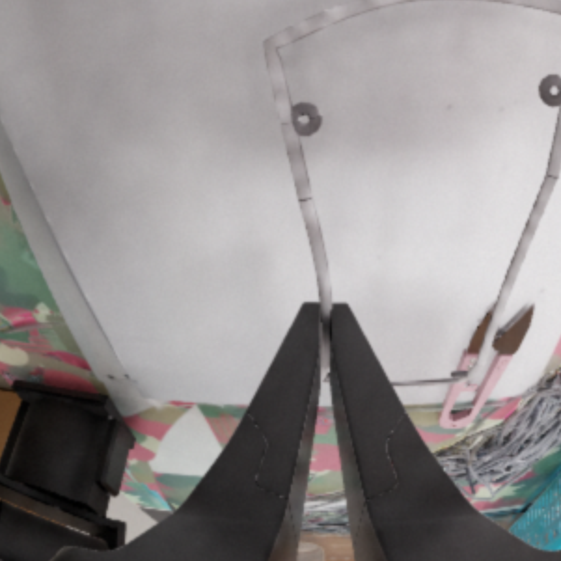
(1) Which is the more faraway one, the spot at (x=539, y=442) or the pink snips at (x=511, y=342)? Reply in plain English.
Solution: I think the spot at (x=539, y=442).
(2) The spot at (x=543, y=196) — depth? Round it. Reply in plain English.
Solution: Somewhere near 8 centimetres.
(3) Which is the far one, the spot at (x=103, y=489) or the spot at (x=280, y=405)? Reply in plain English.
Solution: The spot at (x=103, y=489), it's more distant.
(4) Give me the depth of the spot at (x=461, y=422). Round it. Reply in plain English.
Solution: It's about 26 centimetres away.
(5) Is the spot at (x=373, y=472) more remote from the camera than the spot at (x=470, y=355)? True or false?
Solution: False.
